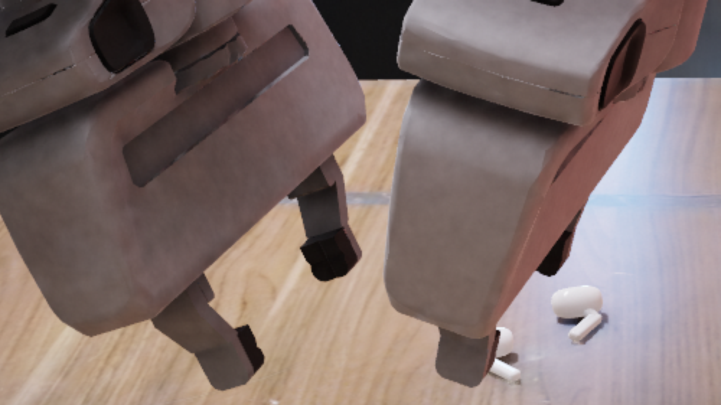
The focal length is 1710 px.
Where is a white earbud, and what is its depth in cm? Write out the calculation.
Pixel: (584, 299)
Edge pixels: (564, 318), (601, 296)
Size in the image = sqrt((601 - 564)**2 + (318 - 296)**2) = 43 px
Real size ~ 2.2 cm
Depth = focal length * real size / size in the image = 1710 * 2.2 / 43 = 87.5 cm
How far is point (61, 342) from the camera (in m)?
0.891
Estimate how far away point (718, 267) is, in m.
0.920
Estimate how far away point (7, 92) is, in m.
0.570
